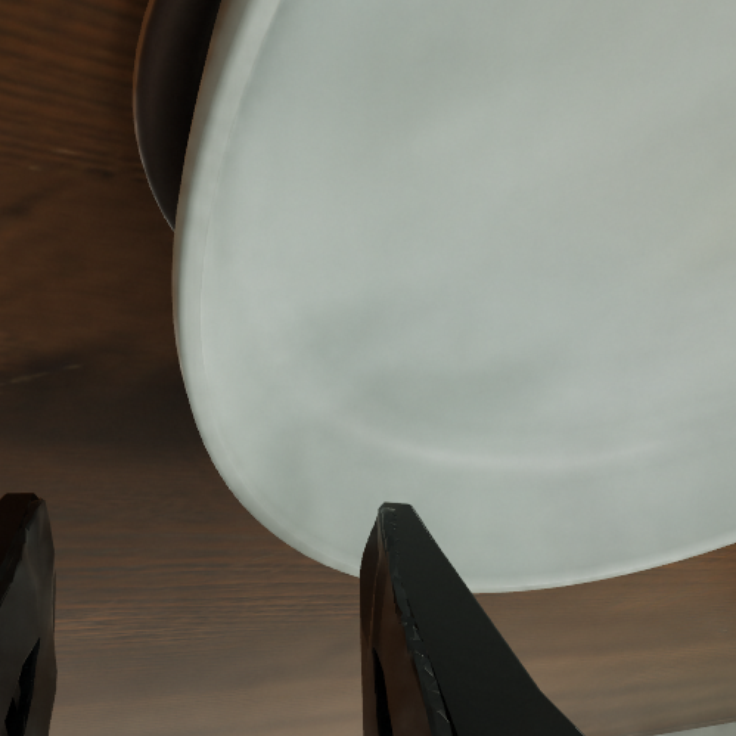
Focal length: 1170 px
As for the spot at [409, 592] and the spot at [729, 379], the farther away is the spot at [729, 379].
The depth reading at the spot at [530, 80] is 13.1 cm.
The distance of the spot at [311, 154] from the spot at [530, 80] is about 2.6 cm.
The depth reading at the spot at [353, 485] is 16.8 cm.
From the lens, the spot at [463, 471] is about 18.9 cm away.
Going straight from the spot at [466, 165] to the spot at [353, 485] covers 5.2 cm.
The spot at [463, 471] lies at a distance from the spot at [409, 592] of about 9.0 cm.
